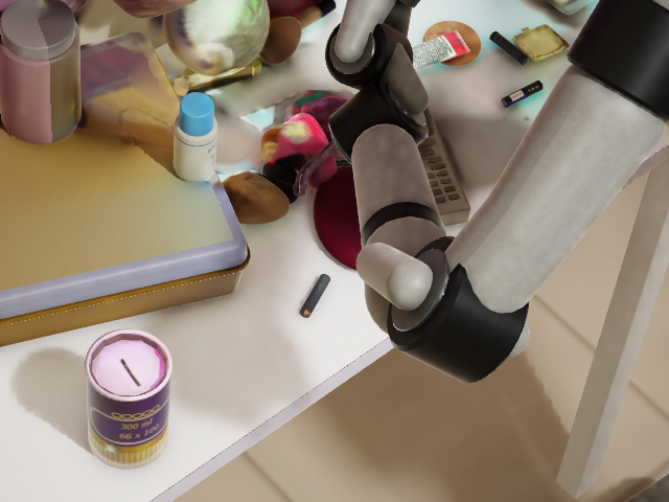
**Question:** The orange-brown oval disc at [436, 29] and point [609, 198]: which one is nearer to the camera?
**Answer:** Point [609, 198].

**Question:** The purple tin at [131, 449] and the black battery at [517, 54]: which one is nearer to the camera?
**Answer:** The purple tin.

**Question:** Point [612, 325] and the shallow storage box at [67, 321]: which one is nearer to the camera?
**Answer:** The shallow storage box at [67, 321].

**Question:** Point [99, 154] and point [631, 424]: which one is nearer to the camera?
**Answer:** Point [99, 154].

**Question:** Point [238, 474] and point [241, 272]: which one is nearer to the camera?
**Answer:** Point [241, 272].

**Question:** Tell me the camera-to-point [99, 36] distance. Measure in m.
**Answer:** 2.10 m.

